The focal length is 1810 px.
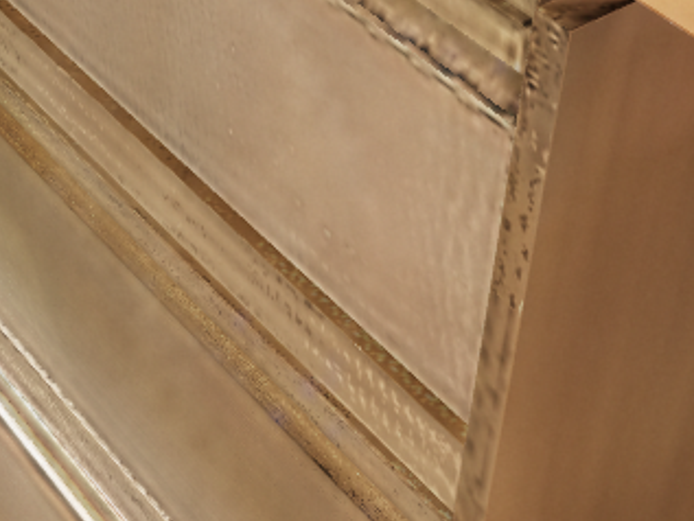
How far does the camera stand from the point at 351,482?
888mm

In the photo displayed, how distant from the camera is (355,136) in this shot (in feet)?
2.570

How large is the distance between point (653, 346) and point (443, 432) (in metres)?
0.098

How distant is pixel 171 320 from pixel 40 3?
0.194 metres

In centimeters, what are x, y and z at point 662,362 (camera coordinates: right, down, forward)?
(13.9, 4.5, 80.4)

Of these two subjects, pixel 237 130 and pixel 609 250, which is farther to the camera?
pixel 237 130

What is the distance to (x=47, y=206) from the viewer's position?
3.573 ft

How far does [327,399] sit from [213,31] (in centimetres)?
18.5

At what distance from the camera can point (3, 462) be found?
1.309m

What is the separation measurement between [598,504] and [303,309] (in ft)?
0.543

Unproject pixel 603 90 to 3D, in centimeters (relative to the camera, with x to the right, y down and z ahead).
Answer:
(9.4, -6.2, 67.0)

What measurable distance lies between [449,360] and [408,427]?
0.053 meters

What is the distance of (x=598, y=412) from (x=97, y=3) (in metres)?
0.351

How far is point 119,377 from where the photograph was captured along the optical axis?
3.534 ft

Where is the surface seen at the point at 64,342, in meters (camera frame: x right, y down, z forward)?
(-0.178, 0.052, 1.133)

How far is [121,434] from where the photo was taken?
43.36 inches

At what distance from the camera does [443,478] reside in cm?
80.7

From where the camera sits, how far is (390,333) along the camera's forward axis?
0.813 meters

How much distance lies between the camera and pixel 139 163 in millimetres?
964
